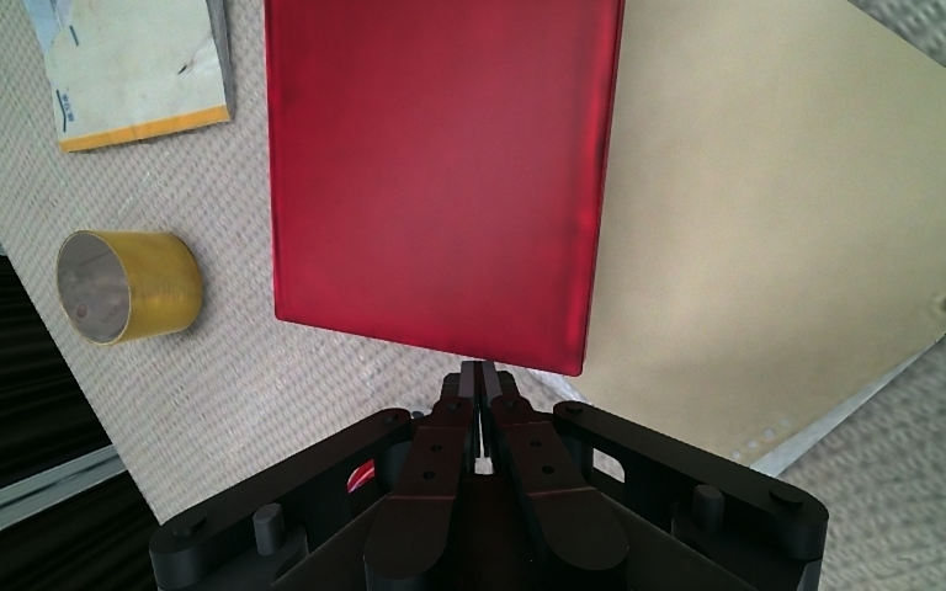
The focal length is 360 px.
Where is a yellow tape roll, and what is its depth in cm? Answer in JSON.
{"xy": [102, 310], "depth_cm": 31.2}
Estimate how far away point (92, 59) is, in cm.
30.9
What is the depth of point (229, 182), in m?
0.291
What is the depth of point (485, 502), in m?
0.072
